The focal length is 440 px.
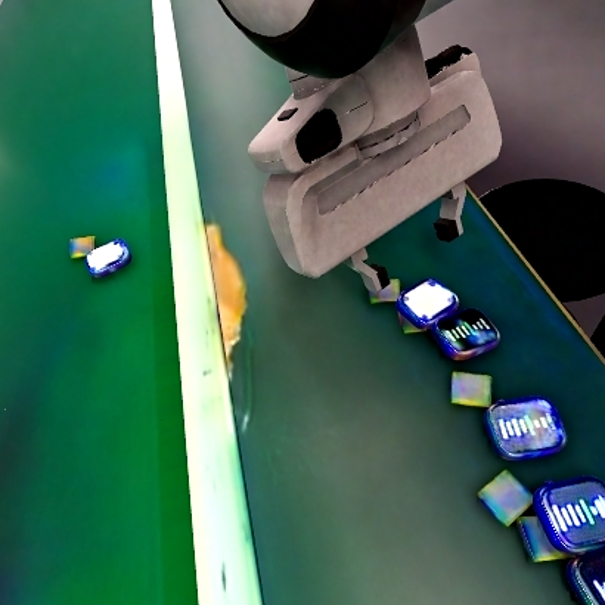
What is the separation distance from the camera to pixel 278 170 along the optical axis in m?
0.292

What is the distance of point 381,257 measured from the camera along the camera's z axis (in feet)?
1.517

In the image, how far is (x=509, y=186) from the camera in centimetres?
88.0

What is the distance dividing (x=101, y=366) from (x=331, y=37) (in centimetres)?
37.7

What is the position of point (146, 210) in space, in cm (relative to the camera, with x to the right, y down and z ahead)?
(-20.5, -11.3, 59.2)

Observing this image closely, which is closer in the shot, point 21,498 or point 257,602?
point 257,602

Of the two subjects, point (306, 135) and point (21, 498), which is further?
point (21, 498)

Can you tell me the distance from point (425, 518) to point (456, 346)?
0.135 metres

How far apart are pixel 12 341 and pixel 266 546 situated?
365 mm

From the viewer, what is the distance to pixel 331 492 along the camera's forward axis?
319 mm

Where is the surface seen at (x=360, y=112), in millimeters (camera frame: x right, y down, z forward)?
(36, -113, 284)

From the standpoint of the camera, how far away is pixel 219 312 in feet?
1.490

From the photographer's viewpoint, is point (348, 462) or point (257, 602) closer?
point (257, 602)

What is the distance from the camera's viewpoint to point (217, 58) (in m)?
0.857

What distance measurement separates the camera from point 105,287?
51.1 centimetres

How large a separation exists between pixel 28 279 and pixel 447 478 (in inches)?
20.53

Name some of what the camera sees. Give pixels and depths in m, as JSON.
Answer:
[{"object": "smartwatch", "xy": [409, 304], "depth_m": 0.393}]

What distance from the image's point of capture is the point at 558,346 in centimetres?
36.3
